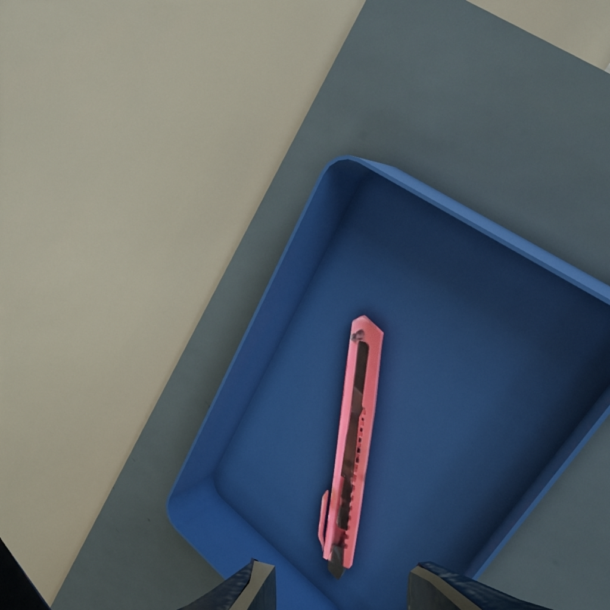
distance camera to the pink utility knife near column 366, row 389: 0.255m
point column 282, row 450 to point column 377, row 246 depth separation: 0.039m
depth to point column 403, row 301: 0.250m
